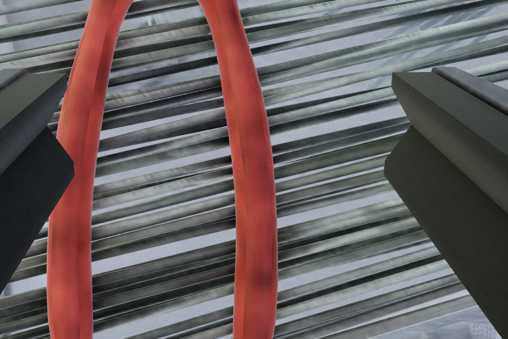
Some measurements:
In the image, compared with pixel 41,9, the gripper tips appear lower.
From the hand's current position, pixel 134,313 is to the left.
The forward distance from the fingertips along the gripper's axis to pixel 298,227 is 5.0 cm.
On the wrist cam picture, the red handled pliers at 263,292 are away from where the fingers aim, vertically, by 5.3 cm down.
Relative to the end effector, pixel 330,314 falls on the right.
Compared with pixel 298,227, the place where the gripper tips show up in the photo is higher.
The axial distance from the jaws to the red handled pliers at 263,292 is 2.5 cm.
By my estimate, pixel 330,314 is 18.8 cm from the camera.
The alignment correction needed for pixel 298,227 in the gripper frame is 2.2 cm right and 4.6 cm down.
